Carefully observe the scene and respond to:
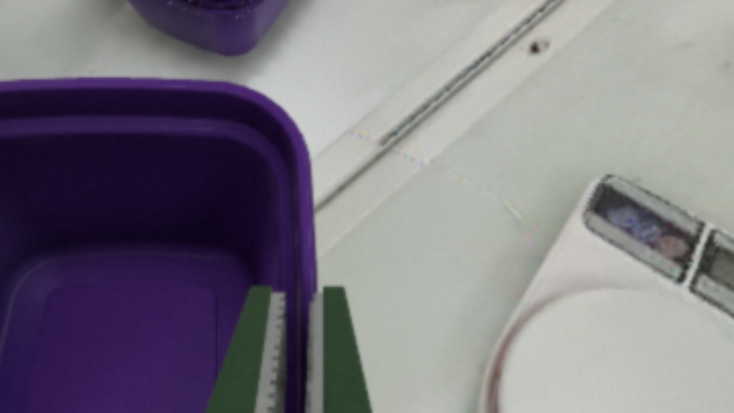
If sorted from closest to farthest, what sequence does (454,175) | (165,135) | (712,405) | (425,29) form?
(165,135)
(712,405)
(454,175)
(425,29)

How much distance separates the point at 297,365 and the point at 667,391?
24.3cm

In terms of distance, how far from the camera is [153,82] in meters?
0.21

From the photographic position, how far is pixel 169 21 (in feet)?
1.54

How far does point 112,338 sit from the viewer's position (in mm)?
252

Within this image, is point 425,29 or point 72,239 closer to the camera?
point 72,239

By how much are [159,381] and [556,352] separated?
20.2 cm

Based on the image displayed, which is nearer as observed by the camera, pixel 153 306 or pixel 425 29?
pixel 153 306

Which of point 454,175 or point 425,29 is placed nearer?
point 454,175

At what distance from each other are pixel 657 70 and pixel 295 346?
0.38m

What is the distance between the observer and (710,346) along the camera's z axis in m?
0.38

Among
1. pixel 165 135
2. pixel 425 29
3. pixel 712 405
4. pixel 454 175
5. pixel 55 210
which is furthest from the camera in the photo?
pixel 425 29

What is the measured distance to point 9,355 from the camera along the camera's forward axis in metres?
0.25

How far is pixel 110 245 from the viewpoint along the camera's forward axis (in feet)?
0.87

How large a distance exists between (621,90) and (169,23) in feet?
0.90

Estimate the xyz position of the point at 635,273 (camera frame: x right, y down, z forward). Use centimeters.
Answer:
(13.4, 3.3, 40.8)

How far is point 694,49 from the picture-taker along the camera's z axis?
19.91 inches

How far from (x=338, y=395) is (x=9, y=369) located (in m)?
0.16

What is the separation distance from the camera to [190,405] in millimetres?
244

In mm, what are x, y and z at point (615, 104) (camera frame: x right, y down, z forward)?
(147, -61, 485)

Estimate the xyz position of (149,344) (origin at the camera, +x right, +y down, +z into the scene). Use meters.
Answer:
(-0.069, 0.044, 0.251)

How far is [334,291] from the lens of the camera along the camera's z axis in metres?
0.18
